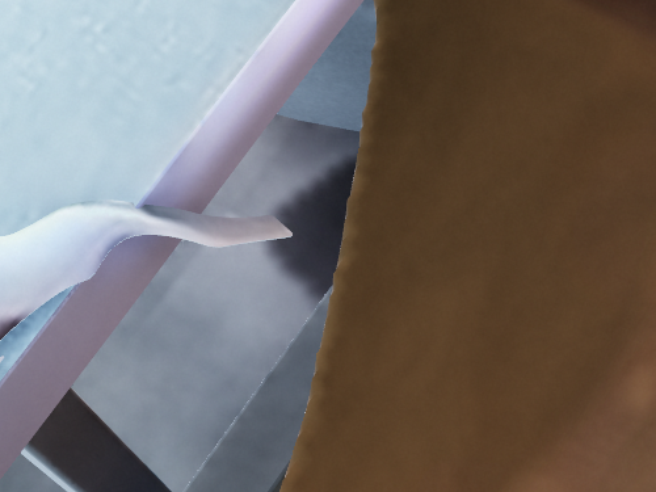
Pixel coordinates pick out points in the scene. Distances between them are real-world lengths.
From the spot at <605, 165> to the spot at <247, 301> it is 635 mm.
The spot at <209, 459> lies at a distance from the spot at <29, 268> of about 708 mm.
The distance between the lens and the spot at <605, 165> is 598 mm.
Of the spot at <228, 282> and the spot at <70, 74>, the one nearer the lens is the spot at <70, 74>.
